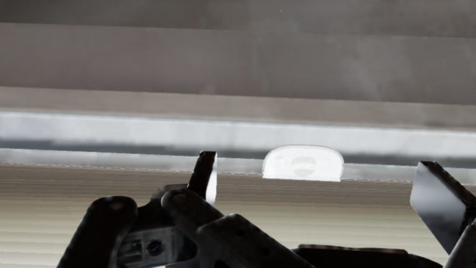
Operator: How much does the wrist need to advance for the fingertips to be even with the point at [268, 192]?
Robot: ~5.7 cm
Operator: Determine the vertical component, in the gripper camera image, of the point at [69, 164]'s offset from the gripper's pointing line.
Robot: 3.7 cm down
Operator: How far past the fingertips, in the pointing direction, is the point at [48, 105]?
Robot: ~9.0 cm
Operator: Up or down, and how much, to bring the fingers in line with the point at [268, 192] in the wrist camera picture?
Robot: 4.8 cm down
Operator: How far away along the pointing direction is the point at [69, 164] from the gripper fingertips?
Robot: ~7.2 cm
Operator: In the left-right direction, how far is the point at [48, 105] from the fingers?
Robot: 17.5 cm left
